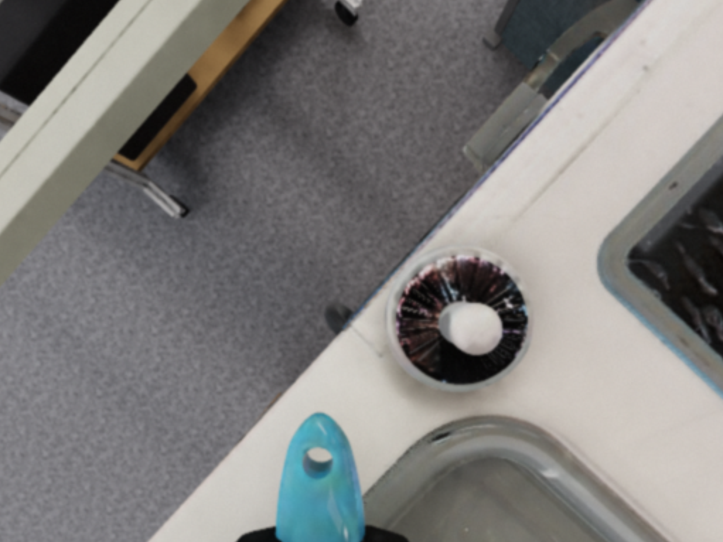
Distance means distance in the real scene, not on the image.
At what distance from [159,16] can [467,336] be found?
0.144m

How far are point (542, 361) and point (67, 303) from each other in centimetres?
88.9

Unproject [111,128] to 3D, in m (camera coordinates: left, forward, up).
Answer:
(0.088, 0.162, 0.047)

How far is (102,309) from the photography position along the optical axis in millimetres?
798

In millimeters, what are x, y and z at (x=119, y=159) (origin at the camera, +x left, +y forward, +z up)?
(384, 723, 160)

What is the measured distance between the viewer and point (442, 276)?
0.434 ft

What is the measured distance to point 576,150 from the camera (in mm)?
154

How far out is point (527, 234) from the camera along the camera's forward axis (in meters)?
0.152

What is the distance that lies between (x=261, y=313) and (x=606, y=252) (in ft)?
2.308

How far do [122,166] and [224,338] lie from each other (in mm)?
323

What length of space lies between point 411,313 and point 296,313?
678 millimetres

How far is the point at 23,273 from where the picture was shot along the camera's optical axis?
31.68 inches

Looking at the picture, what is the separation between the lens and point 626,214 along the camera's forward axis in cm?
15.2

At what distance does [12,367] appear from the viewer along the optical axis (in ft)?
2.608

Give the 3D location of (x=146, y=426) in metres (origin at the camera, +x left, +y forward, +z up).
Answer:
(0.402, 0.783, -0.310)

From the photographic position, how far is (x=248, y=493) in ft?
0.488

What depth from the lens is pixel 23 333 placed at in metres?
0.798
